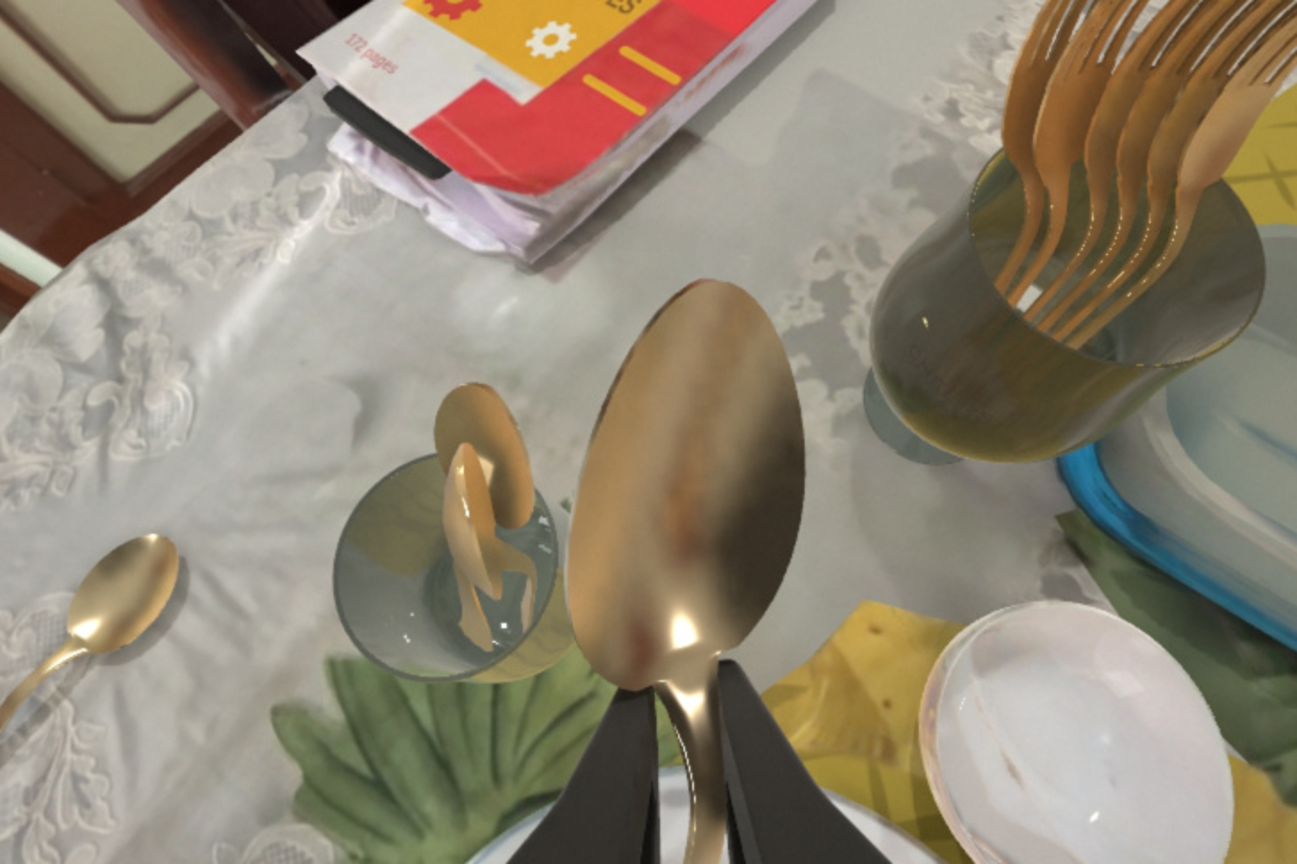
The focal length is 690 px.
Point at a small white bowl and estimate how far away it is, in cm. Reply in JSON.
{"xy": [1062, 689], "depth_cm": 27.3}
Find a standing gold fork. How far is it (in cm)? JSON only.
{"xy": [1246, 108], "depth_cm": 18.0}
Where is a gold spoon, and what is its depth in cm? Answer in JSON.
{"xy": [685, 484], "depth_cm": 9.1}
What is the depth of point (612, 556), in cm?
8.7
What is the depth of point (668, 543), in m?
0.094
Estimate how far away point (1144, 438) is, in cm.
26.0
